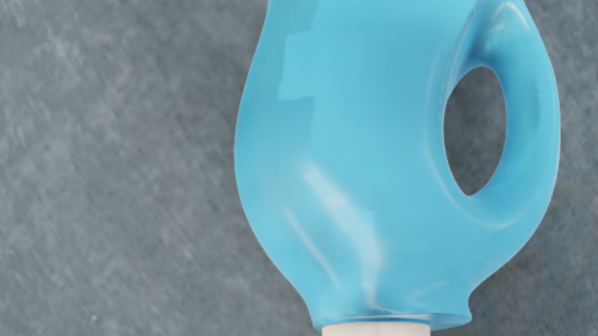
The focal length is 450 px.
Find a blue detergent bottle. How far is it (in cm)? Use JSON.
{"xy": [344, 105], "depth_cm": 14.8}
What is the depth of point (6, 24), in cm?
27.6
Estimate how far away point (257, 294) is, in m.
0.29
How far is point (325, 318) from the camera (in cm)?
13.1
